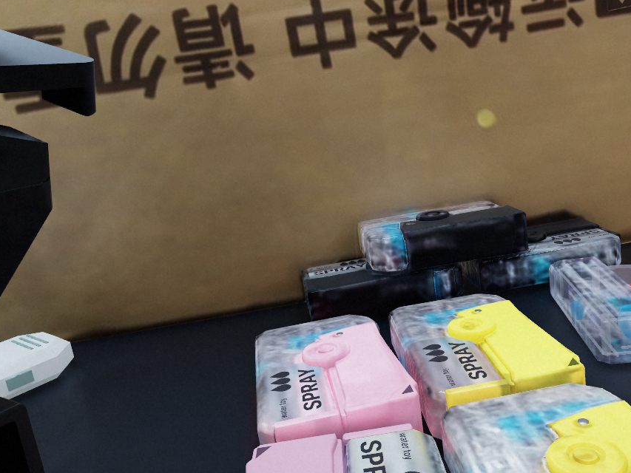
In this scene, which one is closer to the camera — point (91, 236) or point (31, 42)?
point (31, 42)

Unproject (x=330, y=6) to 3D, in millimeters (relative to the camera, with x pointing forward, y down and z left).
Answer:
(341, -134, -9)

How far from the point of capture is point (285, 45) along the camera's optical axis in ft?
1.122

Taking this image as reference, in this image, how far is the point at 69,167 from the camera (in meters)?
0.351

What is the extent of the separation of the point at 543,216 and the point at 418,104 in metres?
0.115

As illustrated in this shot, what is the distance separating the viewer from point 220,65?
0.340 m

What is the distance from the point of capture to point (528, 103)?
0.368 m

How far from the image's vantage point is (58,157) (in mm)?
350

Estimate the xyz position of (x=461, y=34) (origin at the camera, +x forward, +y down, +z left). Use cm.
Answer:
(35.5, -12.5, -9.0)

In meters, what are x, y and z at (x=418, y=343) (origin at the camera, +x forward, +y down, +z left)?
(0.242, 0.044, -0.043)

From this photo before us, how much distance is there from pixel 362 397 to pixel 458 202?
0.203m

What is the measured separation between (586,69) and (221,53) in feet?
0.756

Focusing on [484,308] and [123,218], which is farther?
[123,218]

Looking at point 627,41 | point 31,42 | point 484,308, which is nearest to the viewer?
point 31,42

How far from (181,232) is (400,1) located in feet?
0.627

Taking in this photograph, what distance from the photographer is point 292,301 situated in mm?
380

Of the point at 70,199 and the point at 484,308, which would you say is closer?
the point at 484,308

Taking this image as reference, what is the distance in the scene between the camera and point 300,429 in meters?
0.198

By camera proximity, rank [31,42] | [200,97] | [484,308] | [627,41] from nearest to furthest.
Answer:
[31,42] → [484,308] → [200,97] → [627,41]

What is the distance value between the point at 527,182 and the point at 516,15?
4.14 inches

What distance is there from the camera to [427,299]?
334 mm

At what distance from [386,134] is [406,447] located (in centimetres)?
22.7

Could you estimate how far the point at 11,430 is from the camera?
13.6 centimetres
